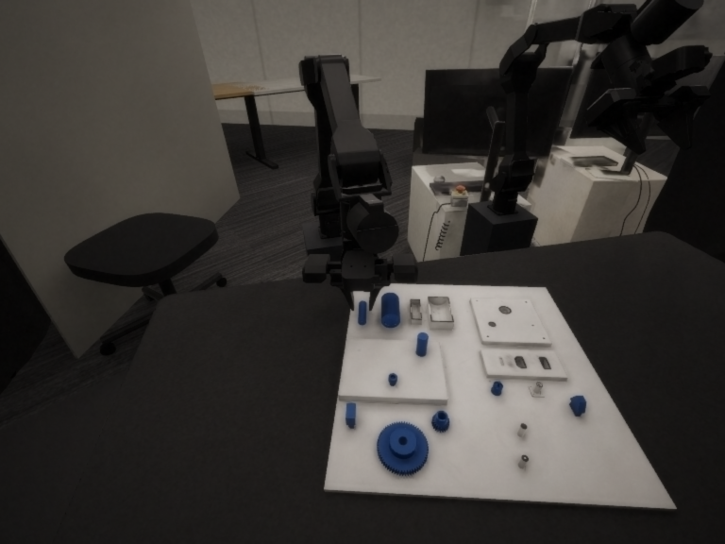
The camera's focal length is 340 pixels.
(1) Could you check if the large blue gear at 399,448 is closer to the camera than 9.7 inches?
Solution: No
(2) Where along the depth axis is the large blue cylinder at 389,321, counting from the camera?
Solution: 22.6 inches
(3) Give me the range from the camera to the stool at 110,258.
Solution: 51.1 inches
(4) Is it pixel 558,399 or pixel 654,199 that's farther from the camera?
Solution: Pixel 654,199
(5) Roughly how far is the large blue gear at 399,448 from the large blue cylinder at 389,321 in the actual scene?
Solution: 8.5 inches
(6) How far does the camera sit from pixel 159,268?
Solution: 48.6 inches
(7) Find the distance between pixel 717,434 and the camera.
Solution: 16.7 inches
